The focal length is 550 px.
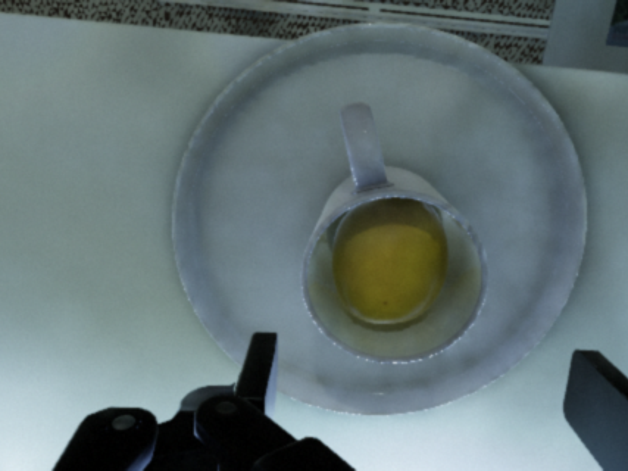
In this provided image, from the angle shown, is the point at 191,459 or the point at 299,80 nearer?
the point at 191,459

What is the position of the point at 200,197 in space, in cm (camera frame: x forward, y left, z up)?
(36.2, 7.5, 2.5)

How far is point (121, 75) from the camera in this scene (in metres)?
0.347

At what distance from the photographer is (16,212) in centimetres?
38.2

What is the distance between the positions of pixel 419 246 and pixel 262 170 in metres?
0.127

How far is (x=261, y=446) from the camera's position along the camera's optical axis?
0.316ft

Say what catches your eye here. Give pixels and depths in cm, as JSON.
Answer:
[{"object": "yellow lemon", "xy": [369, 264], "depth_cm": 27.5}]

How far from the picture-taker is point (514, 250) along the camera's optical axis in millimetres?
360

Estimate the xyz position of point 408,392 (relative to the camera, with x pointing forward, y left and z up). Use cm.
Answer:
(39.6, -6.9, -11.4)

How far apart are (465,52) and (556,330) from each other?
0.205m

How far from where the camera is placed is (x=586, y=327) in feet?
1.251

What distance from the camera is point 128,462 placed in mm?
93

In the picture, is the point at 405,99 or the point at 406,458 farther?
the point at 406,458

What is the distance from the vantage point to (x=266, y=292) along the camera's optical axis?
38.2 centimetres

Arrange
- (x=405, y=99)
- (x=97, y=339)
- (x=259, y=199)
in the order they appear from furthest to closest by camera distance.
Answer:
(x=97, y=339), (x=259, y=199), (x=405, y=99)

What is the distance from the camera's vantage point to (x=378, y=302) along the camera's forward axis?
279 mm

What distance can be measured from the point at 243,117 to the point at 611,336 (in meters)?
0.297

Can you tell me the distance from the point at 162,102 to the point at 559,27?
34.8cm
